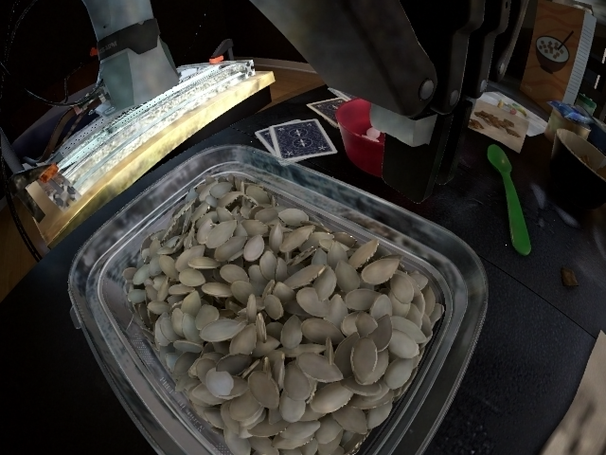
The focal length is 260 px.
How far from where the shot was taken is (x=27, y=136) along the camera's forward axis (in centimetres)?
38.2

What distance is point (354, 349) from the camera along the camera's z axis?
85 mm

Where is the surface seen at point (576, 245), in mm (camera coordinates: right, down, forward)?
(283, 18, 164)

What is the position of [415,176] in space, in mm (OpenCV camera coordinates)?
(40, -18, 86)

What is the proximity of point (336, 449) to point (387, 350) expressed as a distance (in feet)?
0.147

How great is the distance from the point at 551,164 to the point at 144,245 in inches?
16.46

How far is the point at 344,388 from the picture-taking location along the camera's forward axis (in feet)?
0.255

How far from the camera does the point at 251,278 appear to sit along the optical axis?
12.7cm

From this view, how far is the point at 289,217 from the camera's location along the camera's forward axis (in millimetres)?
139

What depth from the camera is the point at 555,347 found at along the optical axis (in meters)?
0.112

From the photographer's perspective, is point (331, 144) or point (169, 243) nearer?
point (169, 243)

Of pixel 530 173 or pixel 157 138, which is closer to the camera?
pixel 530 173

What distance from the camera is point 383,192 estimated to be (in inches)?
8.85

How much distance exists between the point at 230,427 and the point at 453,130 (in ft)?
0.442

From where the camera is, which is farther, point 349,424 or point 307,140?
point 307,140

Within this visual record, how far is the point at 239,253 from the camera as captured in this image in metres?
0.133

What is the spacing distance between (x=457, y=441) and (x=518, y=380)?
5.8 cm
